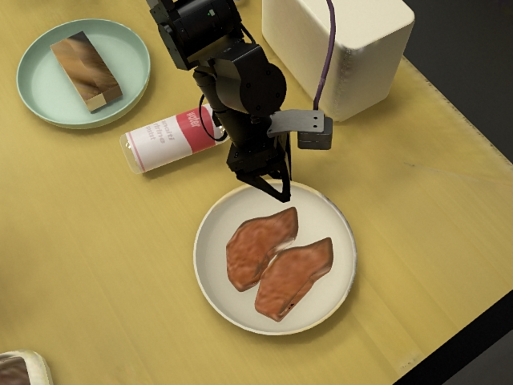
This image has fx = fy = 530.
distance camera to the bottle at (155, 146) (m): 0.719
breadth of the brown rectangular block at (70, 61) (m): 0.029
